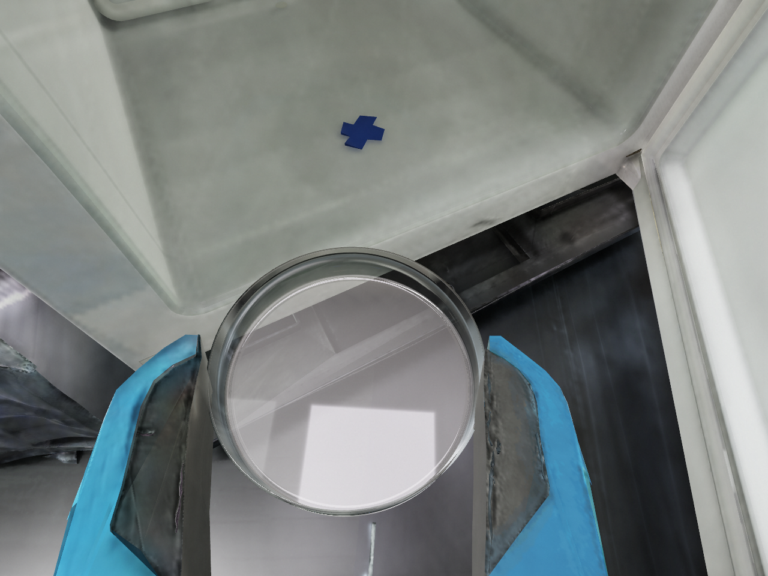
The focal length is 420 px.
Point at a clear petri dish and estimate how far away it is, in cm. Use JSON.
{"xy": [393, 407], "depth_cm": 14.6}
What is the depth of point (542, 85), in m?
0.280
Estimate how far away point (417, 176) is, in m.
0.234
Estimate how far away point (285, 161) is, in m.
0.238
